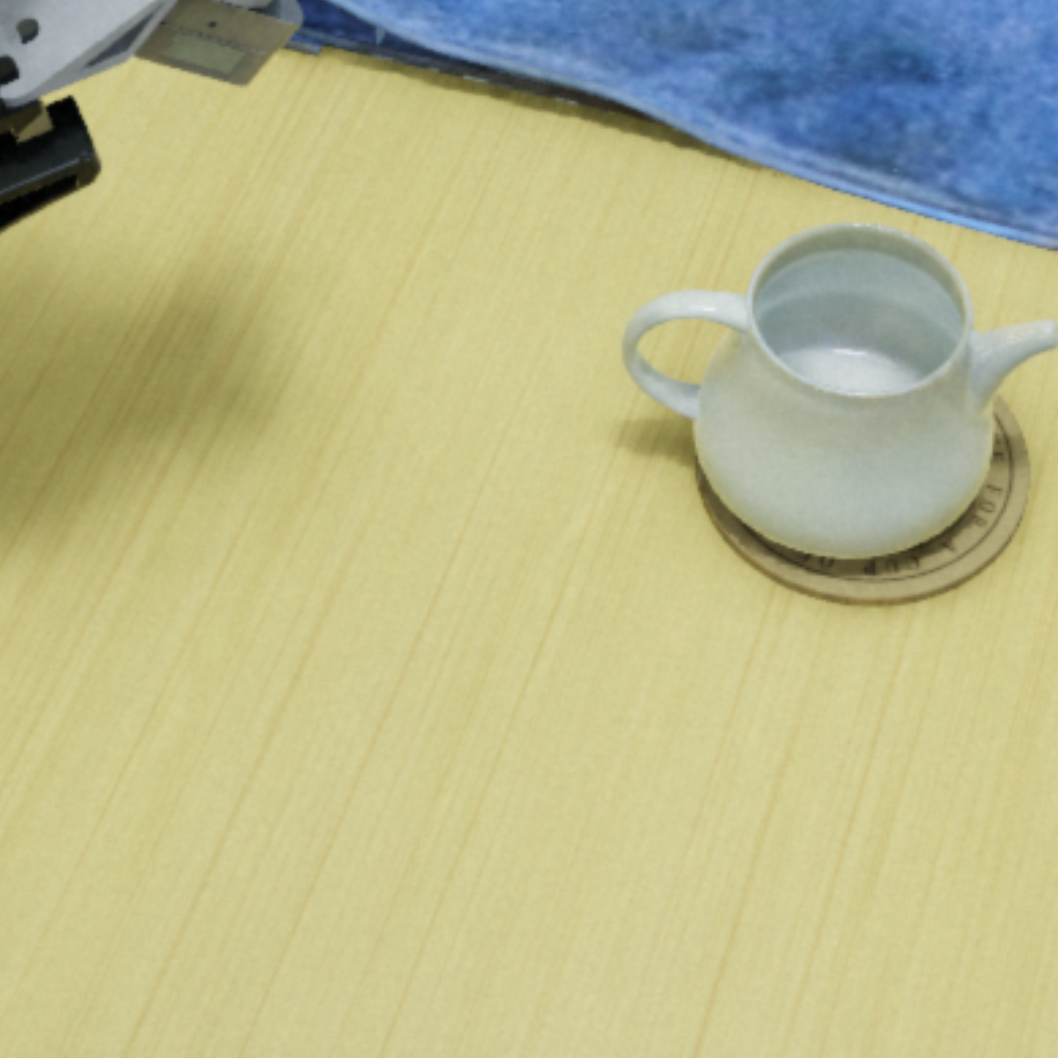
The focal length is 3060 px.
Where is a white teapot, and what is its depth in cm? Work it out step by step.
Pixel: (865, 339)
Edge pixels: (683, 291), (986, 474)
Size in the image = √((986 − 683)² + (474 − 291)²) = 354 px
True size ≈ 10.1 cm
Depth = focal length × true size / size in the image = 3060 × 10.1 / 354 = 87.3 cm
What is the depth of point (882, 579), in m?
0.86
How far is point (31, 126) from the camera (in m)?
0.71
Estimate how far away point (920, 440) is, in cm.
83.0
